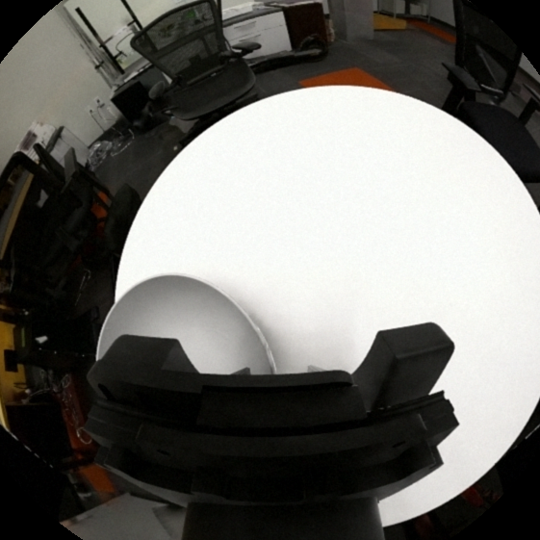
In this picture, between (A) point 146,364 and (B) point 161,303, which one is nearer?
(A) point 146,364

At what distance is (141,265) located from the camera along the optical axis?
0.848ft

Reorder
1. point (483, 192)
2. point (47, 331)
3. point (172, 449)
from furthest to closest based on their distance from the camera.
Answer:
point (47, 331), point (483, 192), point (172, 449)

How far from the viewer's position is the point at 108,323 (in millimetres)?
169

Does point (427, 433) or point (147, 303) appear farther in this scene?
point (147, 303)

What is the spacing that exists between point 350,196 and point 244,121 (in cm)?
20.3

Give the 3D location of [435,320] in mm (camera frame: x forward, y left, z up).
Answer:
(168, -151, -47)

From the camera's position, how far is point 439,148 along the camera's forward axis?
20.9 centimetres

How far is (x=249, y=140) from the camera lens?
27.5 cm

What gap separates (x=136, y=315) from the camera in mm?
191

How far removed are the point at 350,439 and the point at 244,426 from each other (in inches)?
0.67

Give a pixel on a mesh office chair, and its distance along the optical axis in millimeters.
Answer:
[192, 59], 853 millimeters

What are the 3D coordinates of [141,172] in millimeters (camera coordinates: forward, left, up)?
(1453, 982, 740)

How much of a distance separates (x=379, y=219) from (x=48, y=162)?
1641 millimetres

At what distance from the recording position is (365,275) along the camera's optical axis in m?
0.196

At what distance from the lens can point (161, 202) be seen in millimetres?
280

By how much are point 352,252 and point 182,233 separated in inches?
7.49

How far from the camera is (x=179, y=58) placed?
2.684ft

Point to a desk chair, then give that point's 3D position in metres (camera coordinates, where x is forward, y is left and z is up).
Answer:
(16,218), at (0.491, 1.017, 0.193)
